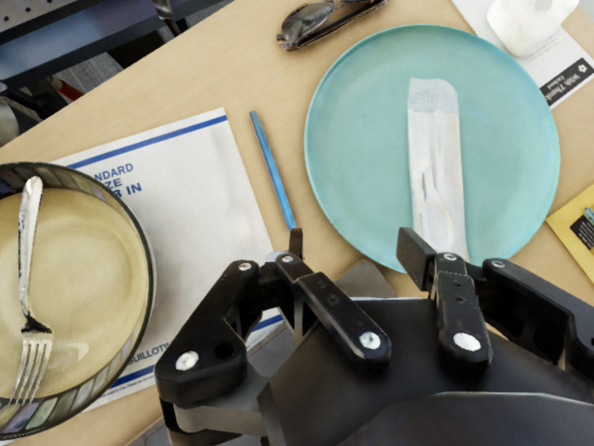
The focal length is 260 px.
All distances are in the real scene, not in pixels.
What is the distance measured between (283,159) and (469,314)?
22.3cm

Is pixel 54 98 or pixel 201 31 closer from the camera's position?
pixel 201 31

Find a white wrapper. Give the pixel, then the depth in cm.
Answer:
(435,197), 25.5 cm

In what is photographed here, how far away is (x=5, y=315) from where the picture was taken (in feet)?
0.795

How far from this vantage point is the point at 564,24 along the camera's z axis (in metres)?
0.283

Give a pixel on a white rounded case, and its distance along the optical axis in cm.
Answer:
(552, 1), 25.6 cm

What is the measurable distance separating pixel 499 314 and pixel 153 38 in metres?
0.584

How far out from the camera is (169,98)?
0.268 m

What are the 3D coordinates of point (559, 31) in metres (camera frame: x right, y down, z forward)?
(0.307, -0.226, 0.281)

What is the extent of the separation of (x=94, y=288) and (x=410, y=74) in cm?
38.7

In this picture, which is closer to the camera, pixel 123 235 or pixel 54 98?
pixel 123 235

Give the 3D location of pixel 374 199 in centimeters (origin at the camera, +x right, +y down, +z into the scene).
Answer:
(8.1, -2.7, 26.8)

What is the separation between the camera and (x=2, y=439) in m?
0.193

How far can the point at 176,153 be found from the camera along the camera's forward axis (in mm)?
264

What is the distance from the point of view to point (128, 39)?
1.022ft

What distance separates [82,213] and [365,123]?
291 mm

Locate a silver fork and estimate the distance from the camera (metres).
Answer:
(35, 336), 0.222 metres

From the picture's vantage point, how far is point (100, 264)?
0.253 metres

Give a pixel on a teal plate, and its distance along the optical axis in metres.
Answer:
[494, 147], 0.273 metres

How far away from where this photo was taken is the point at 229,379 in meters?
0.071

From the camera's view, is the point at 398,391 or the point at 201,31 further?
the point at 201,31
